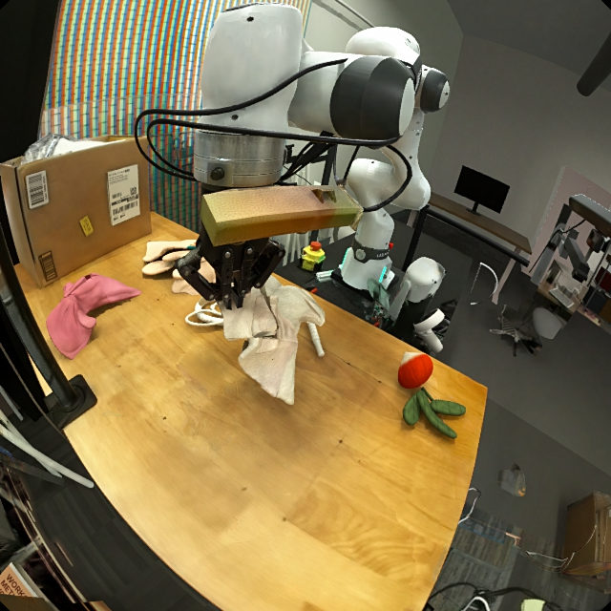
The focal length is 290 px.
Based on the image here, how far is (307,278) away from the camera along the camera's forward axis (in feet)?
3.351

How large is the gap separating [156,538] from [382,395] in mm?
422

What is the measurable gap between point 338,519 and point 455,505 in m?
0.187

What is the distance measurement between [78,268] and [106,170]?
0.890ft

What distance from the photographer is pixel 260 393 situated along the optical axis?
45.5cm

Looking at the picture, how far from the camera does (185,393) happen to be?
0.425 metres

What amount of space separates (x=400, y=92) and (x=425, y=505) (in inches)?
19.79

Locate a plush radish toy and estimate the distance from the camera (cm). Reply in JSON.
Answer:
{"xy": [417, 403], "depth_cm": 46.6}

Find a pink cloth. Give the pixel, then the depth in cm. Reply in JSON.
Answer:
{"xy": [72, 338], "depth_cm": 41.7}

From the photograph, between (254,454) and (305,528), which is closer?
(305,528)

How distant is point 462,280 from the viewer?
50.96 inches

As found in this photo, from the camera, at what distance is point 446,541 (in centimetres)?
28.3

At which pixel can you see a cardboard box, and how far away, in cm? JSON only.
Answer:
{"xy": [82, 194], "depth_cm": 54.1}

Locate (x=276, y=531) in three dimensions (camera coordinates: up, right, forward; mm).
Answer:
(-279, -36, 286)

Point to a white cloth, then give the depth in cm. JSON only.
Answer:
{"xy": [274, 311], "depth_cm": 38.8}

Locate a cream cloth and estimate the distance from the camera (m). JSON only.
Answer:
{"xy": [155, 266], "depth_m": 0.651}

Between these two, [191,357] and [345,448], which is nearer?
[345,448]

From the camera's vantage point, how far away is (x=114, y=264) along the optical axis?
662 mm

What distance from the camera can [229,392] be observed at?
0.445 meters

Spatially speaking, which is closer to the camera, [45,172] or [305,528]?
[305,528]

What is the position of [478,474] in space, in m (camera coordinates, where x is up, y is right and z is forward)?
(-0.899, 0.925, 1.191)

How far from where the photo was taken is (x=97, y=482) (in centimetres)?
27.2
